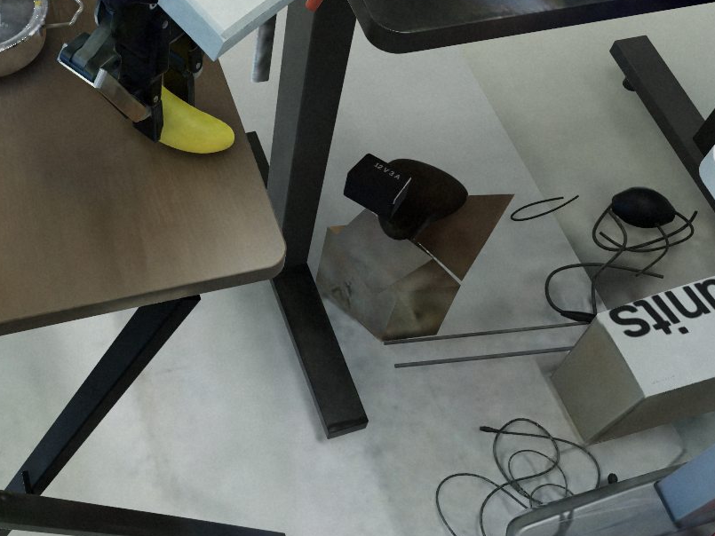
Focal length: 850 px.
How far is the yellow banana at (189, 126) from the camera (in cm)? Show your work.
Actual span ≈ 3.0 cm
Opposite edges: (176, 149), (199, 110)
Apparent span = √((199 − 176)² + (149 − 110)²) = 45 px
Distance = focal length × actual span ÷ apparent span = 850 × 3.0 ÷ 45 = 56.7 cm
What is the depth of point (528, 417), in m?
1.301
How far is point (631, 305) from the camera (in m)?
1.177
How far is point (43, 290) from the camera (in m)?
0.530
